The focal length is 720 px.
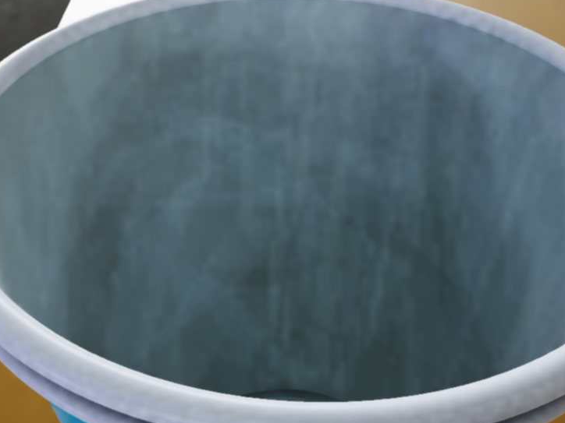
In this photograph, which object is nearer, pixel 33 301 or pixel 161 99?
pixel 33 301

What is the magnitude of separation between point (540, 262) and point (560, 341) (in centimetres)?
1.8

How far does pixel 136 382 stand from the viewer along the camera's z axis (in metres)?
0.064

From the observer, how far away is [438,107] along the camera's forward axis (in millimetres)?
136

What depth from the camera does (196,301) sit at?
166 mm

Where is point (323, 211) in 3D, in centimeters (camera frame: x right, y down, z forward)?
(0.9, 0.0, 15.9)

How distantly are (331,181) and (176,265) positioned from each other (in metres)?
0.038

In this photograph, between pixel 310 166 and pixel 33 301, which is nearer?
pixel 33 301

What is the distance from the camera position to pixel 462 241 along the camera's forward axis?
14.3cm

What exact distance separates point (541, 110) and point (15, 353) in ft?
0.296

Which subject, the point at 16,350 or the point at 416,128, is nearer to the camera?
the point at 16,350

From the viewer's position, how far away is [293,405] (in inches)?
2.46

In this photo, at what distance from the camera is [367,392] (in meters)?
0.183

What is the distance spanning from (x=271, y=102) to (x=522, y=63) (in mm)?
49

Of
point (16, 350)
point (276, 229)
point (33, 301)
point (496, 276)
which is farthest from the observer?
point (276, 229)

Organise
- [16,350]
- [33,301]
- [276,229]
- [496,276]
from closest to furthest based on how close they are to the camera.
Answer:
1. [16,350]
2. [33,301]
3. [496,276]
4. [276,229]

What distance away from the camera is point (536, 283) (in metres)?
0.123

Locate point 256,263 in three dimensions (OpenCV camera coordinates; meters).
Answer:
(-0.006, 0.012, 0.167)

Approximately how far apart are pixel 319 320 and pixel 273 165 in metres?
0.045

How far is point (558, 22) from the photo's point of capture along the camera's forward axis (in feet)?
1.309

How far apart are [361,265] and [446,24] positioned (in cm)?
5.9

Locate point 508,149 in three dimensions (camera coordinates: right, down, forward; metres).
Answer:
(0.040, -0.011, 0.127)

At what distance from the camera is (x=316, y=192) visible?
0.515 feet
